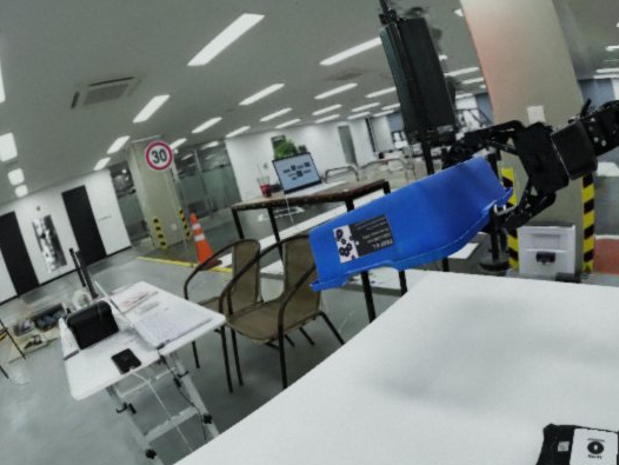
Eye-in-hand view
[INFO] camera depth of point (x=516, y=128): 35 cm.
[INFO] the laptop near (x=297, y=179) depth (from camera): 203 cm.
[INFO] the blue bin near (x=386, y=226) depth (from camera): 37 cm.
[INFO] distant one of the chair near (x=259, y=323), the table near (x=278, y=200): The table.
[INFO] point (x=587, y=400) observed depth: 35 cm.
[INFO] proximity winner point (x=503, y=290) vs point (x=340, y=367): Point (x=340, y=367).
